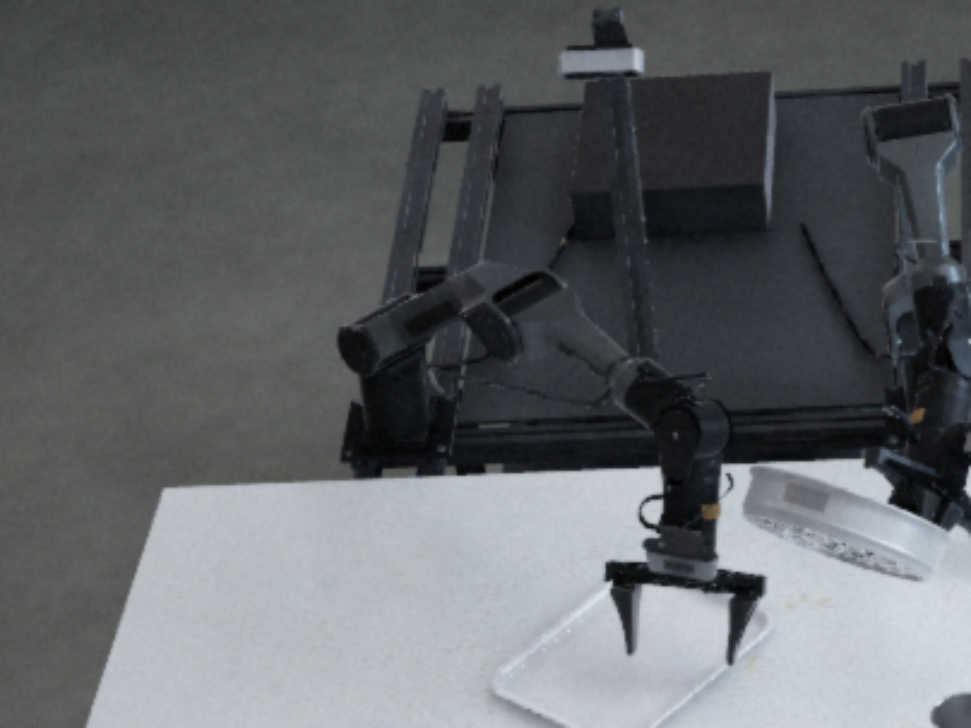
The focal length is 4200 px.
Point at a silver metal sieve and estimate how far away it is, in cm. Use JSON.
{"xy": [856, 522], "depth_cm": 397.8}
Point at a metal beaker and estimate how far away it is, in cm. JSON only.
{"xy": [955, 726], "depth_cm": 412.3}
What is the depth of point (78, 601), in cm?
581.3
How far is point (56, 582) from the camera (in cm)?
585.5
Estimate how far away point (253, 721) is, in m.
4.341
